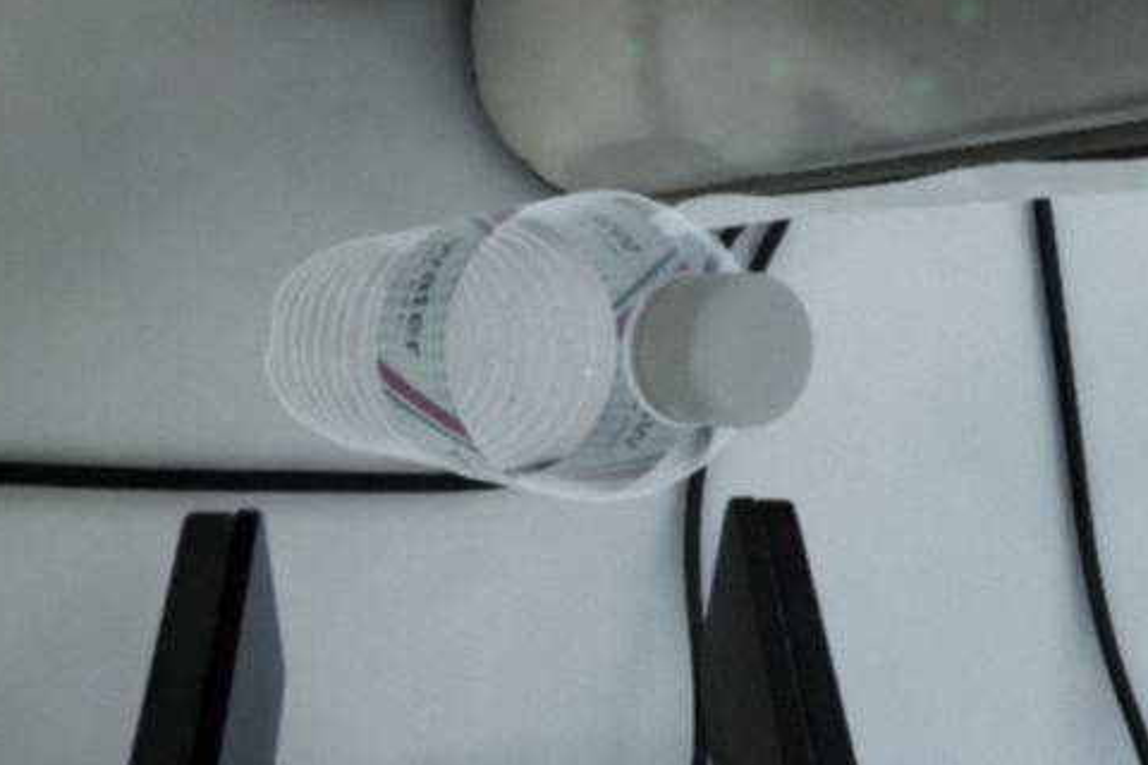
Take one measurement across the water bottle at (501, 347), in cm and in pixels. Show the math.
Physical size ≈ 5.7 cm
Edge pixels: (495, 482), (508, 208)
Size in pixels = sqrt((508 - 495)^2 + (482 - 208)^2) = 274 px
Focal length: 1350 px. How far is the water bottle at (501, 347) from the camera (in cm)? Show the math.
Depth = focal length * physical size / size in pixels = 1350 * 5.7 / 274 = 28.1 cm
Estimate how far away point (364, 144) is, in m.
0.401
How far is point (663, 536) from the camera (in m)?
0.459
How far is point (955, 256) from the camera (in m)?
0.502
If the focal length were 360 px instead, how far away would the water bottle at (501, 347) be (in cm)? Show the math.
Depth = focal length * physical size / size in pixels = 360 * 5.7 / 274 = 7.5 cm
